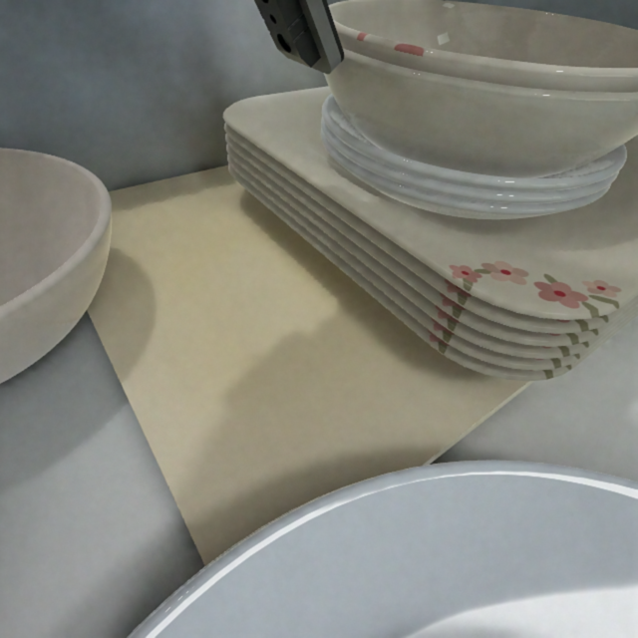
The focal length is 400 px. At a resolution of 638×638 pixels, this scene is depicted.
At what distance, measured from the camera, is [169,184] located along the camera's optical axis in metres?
0.285

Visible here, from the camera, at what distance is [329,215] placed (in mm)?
184

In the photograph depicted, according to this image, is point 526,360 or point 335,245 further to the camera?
point 335,245

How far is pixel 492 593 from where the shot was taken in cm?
11.0

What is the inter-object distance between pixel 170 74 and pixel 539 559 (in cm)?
30.8

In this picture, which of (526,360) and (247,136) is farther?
(247,136)

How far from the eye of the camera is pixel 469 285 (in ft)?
0.435

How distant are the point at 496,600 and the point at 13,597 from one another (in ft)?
0.450

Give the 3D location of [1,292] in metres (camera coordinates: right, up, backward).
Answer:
(-0.158, 0.013, -0.201)

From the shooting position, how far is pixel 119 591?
11.9cm

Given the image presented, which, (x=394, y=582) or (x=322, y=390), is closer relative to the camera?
(x=394, y=582)

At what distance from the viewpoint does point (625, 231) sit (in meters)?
0.174

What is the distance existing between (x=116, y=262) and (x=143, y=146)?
102mm

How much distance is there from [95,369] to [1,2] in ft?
0.608

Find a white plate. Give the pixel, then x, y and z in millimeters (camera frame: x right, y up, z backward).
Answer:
[469,208], at (62, 45, -166)

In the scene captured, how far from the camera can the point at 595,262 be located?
15.3cm

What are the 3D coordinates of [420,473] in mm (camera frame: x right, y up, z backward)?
(29, -44, -116)

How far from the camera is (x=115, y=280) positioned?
0.682 ft
